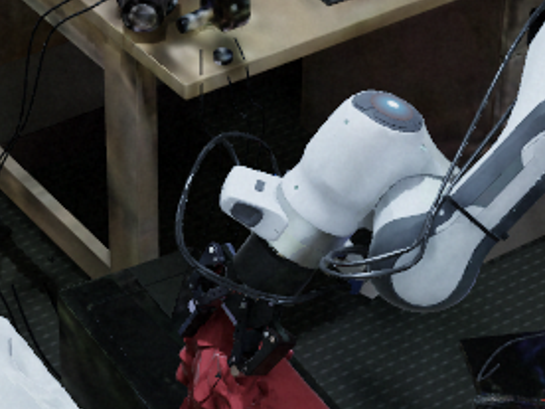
Prompt: What distance is there between the black cylinder at (x=151, y=4) and the point at (x=30, y=143)? Use feet. Reply in plain English.
Response: A string stretched from the black cylinder at (x=151, y=4) to the point at (x=30, y=143) would measure 3.6 ft.

Prompt: What distance separates the point at (x=273, y=279) from the camera? Use feet. Reply in plain English.
Response: By my estimate, the point at (x=273, y=279) is 6.7 ft from the camera.

Prompt: What's the range from the camera to the black cylinder at (x=151, y=4)? Use feet. Reply in plain English.
Response: The black cylinder at (x=151, y=4) appears at a camera distance of 10.0 ft.

Prompt: I'd like the distance from the camera to the point at (x=12, y=392). Use feet. Reply in plain English.
Response: The picture puts the point at (x=12, y=392) at a depth of 6.2 ft.

Prompt: Do you think the point at (x=380, y=330) or the point at (x=419, y=196) is closer to the camera? Reply in plain English.
Response: Checking the point at (x=380, y=330) against the point at (x=419, y=196), the one with less depth is the point at (x=419, y=196).

Prompt: What's the spatial distance between the point at (x=12, y=392) and the point at (x=273, y=279)? Use feet. Reply in plain English.
Response: The estimated distance from the point at (x=273, y=279) to the point at (x=12, y=392) is 1.0 ft.

